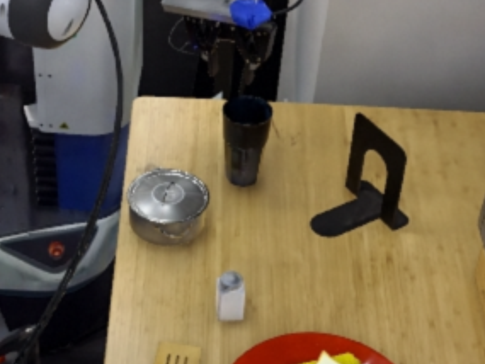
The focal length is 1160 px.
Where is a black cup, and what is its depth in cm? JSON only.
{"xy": [245, 155], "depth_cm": 177.1}
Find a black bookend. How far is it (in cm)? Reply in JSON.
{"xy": [388, 210], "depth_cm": 174.1}
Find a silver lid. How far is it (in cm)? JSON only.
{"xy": [167, 206], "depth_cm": 169.6}
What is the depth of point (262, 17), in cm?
156.6
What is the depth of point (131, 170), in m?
1.847
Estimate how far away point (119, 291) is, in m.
1.647
